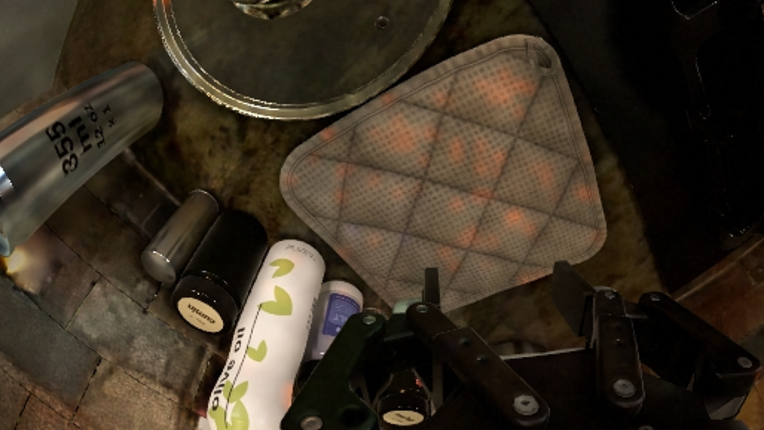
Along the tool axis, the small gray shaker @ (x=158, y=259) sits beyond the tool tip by 15 millimetres.
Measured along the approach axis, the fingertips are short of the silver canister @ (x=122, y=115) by 7 millimetres.
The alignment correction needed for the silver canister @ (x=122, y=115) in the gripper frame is 220 millimetres to the left and 98 millimetres up.
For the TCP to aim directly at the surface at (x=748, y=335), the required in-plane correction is 315 millimetres to the right and 108 millimetres down.
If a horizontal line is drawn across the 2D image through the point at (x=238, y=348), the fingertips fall above it.
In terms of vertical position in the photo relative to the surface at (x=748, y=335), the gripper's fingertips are further up.
